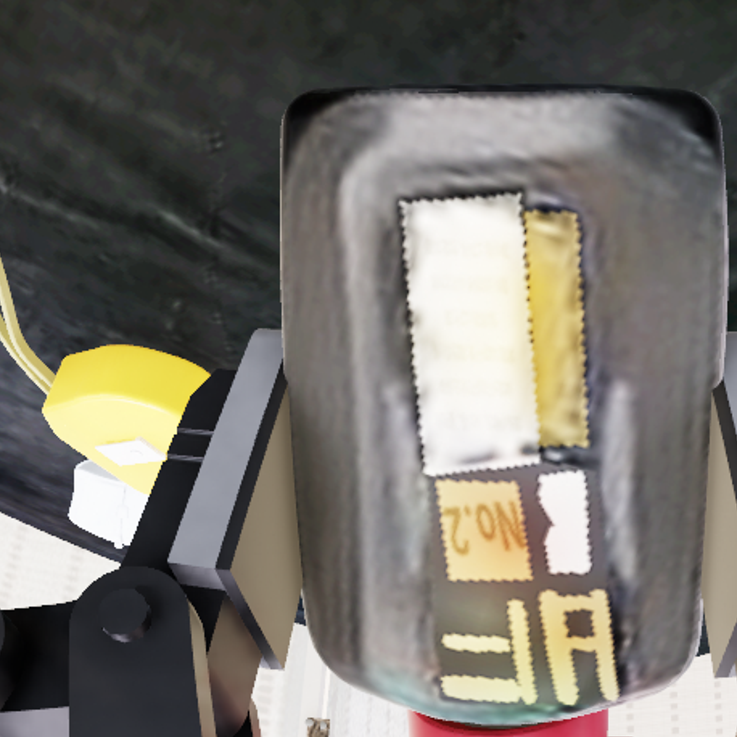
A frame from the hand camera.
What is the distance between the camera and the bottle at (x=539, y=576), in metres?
0.091
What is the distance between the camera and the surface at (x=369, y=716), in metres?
0.823
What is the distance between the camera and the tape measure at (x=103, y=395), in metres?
0.299
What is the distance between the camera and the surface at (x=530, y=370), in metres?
0.085
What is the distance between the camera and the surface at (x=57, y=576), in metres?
0.790
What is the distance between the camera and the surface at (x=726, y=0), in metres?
0.173
